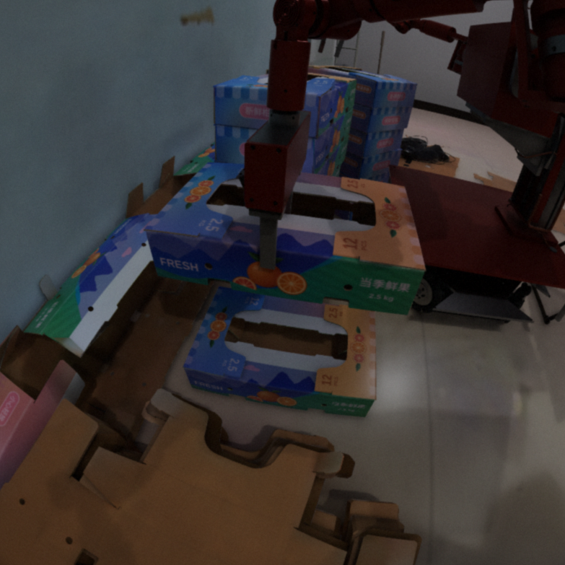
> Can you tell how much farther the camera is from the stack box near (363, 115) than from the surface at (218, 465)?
50 cm.
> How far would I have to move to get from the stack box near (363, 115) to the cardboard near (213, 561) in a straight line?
117 cm.
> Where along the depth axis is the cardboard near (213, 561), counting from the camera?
32 cm.
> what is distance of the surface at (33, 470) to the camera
35 cm.
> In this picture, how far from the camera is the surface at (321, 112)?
58 cm.
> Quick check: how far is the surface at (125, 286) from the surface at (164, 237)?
21 cm.
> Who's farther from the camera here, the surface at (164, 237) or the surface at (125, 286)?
The surface at (125, 286).
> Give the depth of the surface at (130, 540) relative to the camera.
33 cm.
